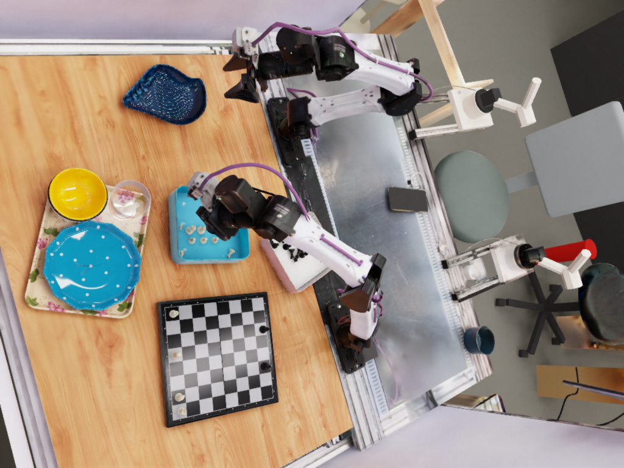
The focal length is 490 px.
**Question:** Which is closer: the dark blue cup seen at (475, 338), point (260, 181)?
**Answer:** Point (260, 181).

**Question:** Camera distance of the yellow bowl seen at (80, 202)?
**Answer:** 1.09 meters.

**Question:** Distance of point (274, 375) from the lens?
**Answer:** 1.27 meters.

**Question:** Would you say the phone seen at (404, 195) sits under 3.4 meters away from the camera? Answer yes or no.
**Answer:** Yes.

